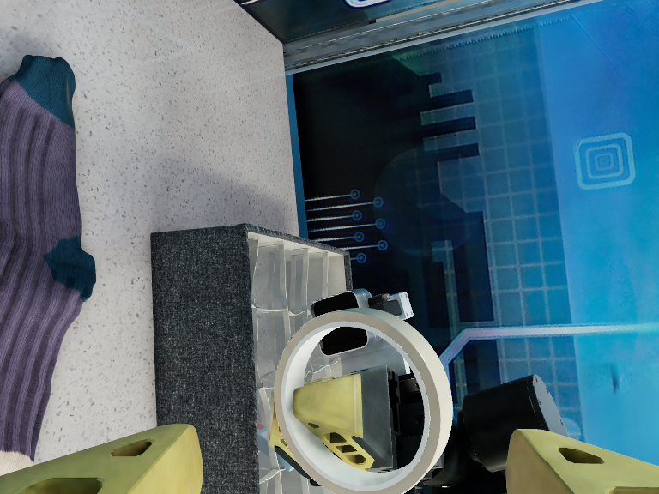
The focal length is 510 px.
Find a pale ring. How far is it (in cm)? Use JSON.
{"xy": [419, 358], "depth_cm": 23.5}
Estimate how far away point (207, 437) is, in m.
0.456
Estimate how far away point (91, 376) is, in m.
0.409
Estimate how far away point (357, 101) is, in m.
0.870
